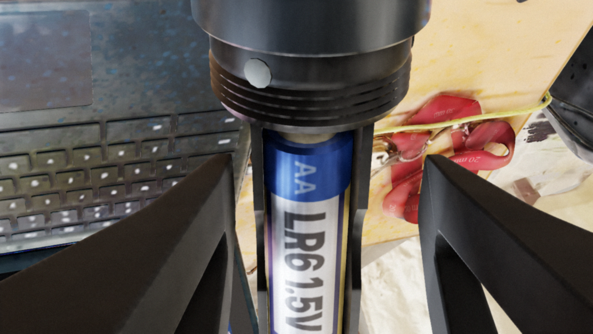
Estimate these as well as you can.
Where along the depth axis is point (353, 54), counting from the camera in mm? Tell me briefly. I'd say 88 mm.
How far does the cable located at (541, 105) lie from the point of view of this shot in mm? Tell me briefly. 510 mm.
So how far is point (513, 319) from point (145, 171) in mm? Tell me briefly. About 352 mm apart.
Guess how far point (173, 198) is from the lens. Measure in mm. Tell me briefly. 86 mm, roughly.
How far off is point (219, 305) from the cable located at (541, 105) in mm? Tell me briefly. ~460 mm
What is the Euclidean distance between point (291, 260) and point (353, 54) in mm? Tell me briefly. The distance is about 38 mm.
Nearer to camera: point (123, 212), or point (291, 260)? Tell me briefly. point (291, 260)
